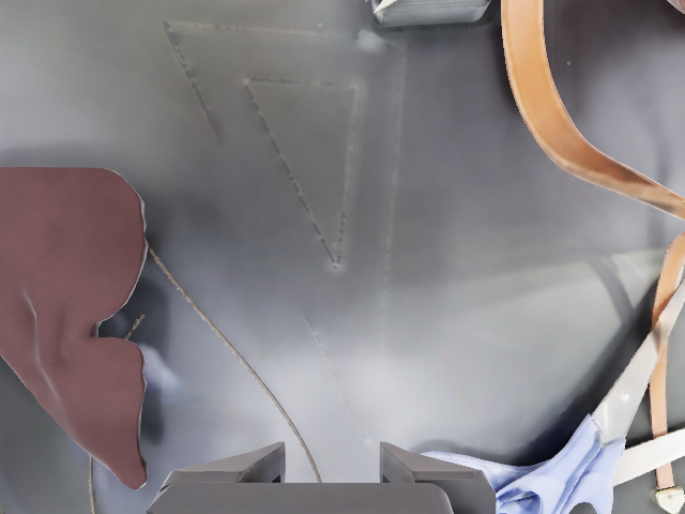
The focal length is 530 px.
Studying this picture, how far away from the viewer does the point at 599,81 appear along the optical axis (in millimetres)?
269

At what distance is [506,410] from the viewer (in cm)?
27.9

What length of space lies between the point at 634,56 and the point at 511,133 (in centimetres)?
7.2

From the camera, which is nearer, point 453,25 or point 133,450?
point 133,450

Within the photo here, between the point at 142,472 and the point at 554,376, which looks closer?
the point at 142,472

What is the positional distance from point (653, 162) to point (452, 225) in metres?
0.107

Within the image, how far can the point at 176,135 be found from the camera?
27.4cm

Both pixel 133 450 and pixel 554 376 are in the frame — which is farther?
pixel 554 376

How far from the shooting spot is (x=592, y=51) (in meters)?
0.268

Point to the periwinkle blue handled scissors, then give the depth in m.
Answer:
[592,460], 0.262 m

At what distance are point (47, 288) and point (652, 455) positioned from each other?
0.996 feet

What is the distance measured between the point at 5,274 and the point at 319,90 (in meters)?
0.169

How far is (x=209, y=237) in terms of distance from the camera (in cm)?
27.7

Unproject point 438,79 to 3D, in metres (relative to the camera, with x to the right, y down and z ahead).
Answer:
(0.049, -0.091, 0.270)

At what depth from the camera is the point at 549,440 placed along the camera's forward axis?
0.918 ft

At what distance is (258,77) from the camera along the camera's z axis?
271 mm

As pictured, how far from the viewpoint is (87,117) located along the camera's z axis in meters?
0.274

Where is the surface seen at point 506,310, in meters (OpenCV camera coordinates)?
(0.086, 0.028, 0.276)
